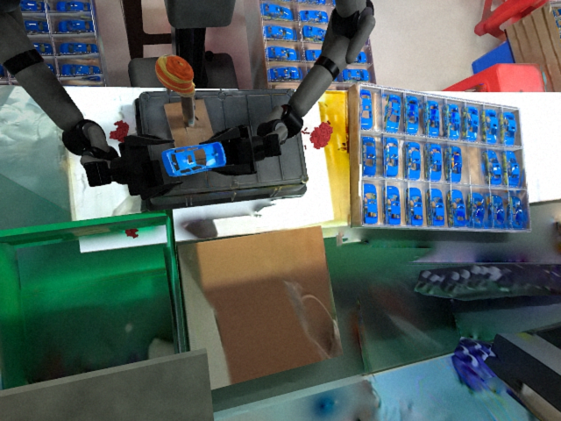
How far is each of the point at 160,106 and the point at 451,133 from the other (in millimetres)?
942

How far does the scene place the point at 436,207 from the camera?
1082 millimetres

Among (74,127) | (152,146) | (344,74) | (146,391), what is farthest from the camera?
(344,74)

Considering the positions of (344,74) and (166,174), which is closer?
(166,174)

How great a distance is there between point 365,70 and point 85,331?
4.324 ft

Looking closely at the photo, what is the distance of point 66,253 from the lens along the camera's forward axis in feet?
2.680

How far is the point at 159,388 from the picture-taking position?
50.9cm

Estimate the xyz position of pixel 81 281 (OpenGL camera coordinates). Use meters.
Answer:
(-0.488, -0.175, -0.819)

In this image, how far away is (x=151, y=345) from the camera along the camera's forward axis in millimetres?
844

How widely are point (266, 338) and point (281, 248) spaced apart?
0.233m

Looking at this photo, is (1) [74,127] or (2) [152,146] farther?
(2) [152,146]

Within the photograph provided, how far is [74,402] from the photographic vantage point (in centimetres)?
47.7

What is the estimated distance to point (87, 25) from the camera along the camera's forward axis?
1271 millimetres

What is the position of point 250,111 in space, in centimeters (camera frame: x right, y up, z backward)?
(-8.1, 26.3, -89.2)

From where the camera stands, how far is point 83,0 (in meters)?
1.278

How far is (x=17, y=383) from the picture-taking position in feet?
2.388

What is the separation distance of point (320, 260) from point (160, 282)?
42.8 cm
